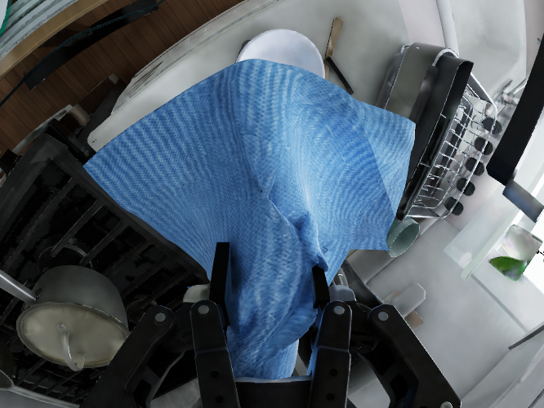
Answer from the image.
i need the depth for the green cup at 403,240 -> 22.0 inches
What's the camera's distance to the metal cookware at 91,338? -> 12.2 inches
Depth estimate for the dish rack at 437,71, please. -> 13.2 inches
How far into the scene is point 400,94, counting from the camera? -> 15.4 inches
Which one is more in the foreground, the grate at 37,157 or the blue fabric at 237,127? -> the blue fabric
